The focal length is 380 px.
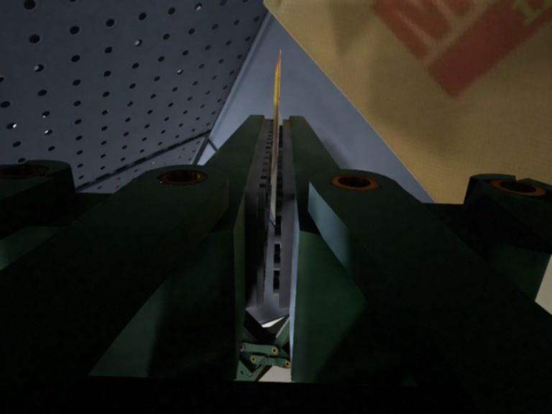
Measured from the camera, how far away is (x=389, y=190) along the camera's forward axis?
0.04 m

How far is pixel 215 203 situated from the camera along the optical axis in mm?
43

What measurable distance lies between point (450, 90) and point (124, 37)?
0.24 meters

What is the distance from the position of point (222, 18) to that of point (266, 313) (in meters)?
0.48

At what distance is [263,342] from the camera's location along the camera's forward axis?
44.8cm

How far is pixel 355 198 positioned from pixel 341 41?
147 millimetres

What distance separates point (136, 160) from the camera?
460 millimetres

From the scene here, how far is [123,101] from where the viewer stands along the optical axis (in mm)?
344

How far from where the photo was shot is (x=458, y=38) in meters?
0.14

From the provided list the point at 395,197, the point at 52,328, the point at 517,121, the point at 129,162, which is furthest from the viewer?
the point at 129,162

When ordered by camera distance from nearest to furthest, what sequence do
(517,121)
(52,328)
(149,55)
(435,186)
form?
(52,328), (517,121), (435,186), (149,55)

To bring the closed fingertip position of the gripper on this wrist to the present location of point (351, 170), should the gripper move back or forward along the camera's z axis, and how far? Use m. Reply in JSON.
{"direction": "back", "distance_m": 0.071}

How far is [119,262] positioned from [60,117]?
1.088ft

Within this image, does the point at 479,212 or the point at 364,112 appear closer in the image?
the point at 479,212

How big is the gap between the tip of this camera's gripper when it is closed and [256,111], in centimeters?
31.8

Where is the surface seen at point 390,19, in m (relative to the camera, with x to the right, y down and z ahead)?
(0.045, -0.074, 0.148)

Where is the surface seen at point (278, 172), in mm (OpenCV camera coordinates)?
(1, -7, 74)

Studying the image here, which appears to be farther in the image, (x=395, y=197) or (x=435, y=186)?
(x=435, y=186)

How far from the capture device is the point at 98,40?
26.4cm

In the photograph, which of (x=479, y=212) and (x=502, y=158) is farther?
(x=502, y=158)

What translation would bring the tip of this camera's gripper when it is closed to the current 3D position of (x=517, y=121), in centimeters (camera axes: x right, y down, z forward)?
(8.7, -1.3, 1.4)

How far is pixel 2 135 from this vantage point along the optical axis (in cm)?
27.8

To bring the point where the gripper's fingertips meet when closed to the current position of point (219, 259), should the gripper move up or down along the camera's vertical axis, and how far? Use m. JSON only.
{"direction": "down", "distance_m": 0.023}

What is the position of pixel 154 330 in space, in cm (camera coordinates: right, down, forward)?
(-1.6, 1.6, 4.9)

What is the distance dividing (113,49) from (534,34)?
0.879 ft

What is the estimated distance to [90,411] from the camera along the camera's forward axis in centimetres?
2.2

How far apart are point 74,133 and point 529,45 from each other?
13.33 inches
